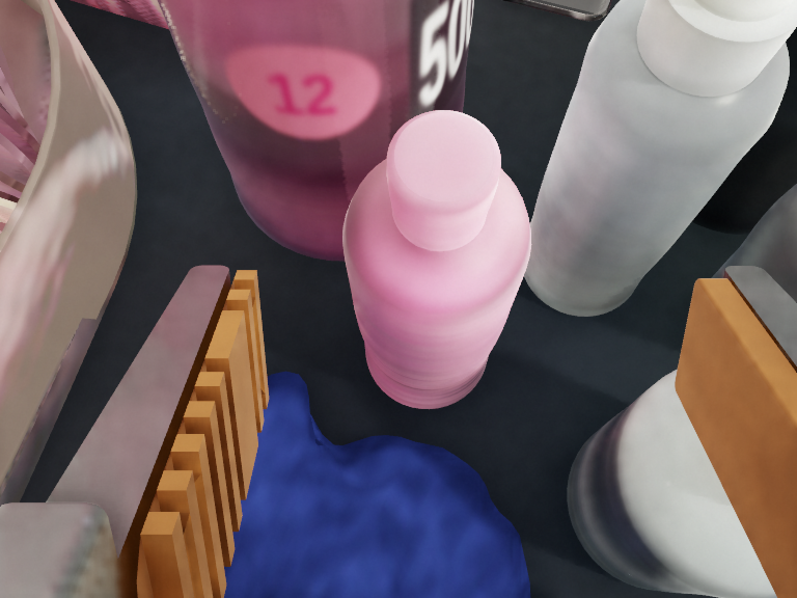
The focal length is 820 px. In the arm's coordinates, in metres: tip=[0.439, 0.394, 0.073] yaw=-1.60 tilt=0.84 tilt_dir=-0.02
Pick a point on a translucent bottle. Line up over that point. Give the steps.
Translucent bottle: at (619, 226)
Spot straight below the gripper: (435, 470)
Error right in the image ~ 0.038 m
Error up in the image ~ 0.044 m
Image right, in the arm's axes = (cos(yaw), sin(yaw)) = (cos(-1.60), sin(-1.60)) = (-0.029, -1.000)
Image up, in the arm's axes = (-sin(yaw), cos(yaw)) = (1.000, -0.029)
Move = error right * image right + error up * image up = 0.038 * (-0.029, -1.000) + 0.044 * (1.000, -0.029) = (0.043, -0.039) m
Goal = tip + move = (0.439, 0.394) + (0.043, -0.039) = (0.482, 0.355) m
Length of the move = sqrt(0.043**2 + (-0.039)**2) = 0.058 m
Lined up to begin with (within 0.02 m)? 0.058 >= 0.02, so no
